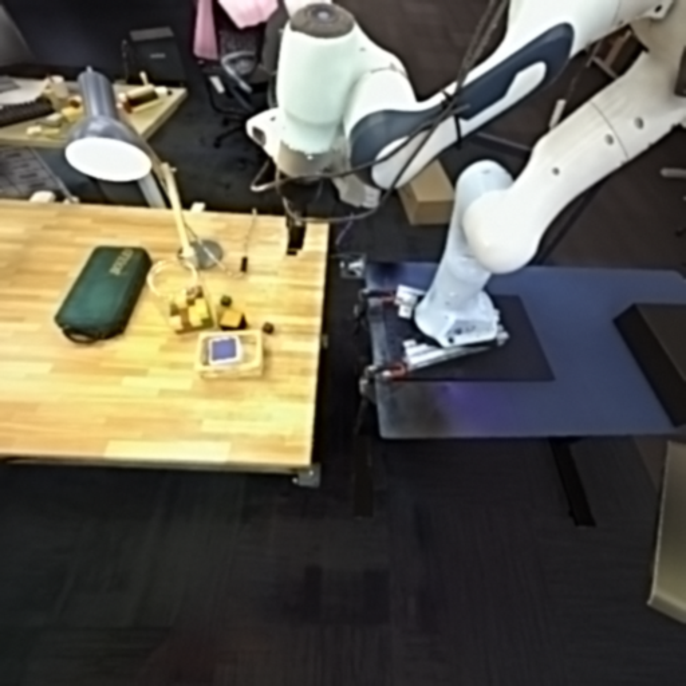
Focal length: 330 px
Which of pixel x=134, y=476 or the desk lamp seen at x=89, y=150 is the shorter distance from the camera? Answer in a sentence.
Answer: Looking at pixel x=134, y=476 and the desk lamp seen at x=89, y=150, what sits nearer the lens is the desk lamp seen at x=89, y=150.
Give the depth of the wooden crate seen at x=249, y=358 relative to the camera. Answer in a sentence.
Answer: The camera is separated from the wooden crate seen at x=249, y=358 by 91.6 centimetres.
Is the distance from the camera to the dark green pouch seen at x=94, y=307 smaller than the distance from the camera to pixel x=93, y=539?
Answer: yes
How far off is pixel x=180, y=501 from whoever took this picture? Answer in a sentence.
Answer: The camera is separated from pixel x=180, y=501 by 135.6 centimetres.
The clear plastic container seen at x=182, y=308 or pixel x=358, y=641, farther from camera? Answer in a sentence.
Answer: Of the clear plastic container seen at x=182, y=308 and pixel x=358, y=641, the more distant from the viewpoint is pixel x=358, y=641.
